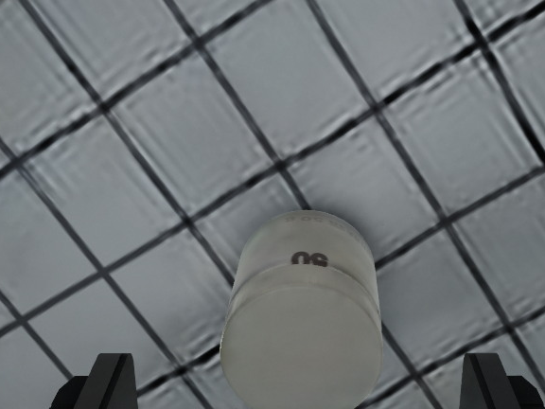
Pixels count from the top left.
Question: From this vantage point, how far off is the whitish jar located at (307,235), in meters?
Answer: Roughly 0.242 m

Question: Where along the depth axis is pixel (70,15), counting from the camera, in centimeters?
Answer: Roughly 24.6 cm

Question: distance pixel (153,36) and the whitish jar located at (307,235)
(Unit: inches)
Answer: Roughly 3.1 in

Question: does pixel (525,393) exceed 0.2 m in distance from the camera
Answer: Nope

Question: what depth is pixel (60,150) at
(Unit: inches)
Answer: Roughly 10.3 in

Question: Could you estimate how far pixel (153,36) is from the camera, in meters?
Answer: Roughly 0.247 m

